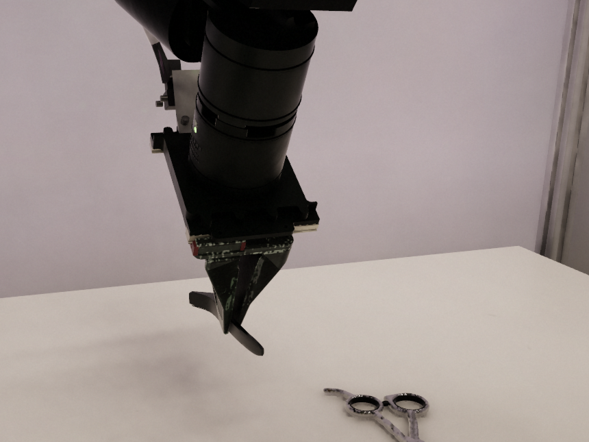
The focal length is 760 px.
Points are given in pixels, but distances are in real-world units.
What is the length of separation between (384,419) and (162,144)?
229 millimetres

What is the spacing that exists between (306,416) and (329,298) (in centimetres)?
23.2

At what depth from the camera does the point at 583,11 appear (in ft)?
2.915

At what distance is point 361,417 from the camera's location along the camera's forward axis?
19.95 inches

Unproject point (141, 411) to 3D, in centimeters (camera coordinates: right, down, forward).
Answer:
(-10.4, 13.0, 50.6)

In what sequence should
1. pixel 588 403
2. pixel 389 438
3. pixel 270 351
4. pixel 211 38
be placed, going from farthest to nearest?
pixel 270 351, pixel 588 403, pixel 389 438, pixel 211 38

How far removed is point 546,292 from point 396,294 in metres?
0.151

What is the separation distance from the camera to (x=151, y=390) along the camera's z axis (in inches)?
21.07

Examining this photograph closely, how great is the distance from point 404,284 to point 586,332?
0.599 feet

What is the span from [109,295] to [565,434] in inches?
16.75

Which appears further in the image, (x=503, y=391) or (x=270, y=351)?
(x=270, y=351)

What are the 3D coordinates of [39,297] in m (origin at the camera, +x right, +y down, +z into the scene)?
(-0.243, 0.073, 0.708)

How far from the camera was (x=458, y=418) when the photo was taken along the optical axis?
51.4 cm

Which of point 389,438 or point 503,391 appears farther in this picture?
point 503,391

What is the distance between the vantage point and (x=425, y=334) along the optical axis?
65.3cm

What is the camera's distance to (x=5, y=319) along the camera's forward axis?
2.144 feet

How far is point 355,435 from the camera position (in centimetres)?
48.7

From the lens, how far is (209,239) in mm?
434

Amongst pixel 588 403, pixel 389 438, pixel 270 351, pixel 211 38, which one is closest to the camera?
pixel 211 38

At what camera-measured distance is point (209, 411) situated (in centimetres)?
51.0

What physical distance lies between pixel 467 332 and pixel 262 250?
282 millimetres

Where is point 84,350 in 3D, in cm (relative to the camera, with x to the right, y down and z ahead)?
(-16.9, 10.4, 59.7)

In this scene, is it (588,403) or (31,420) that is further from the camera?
(588,403)
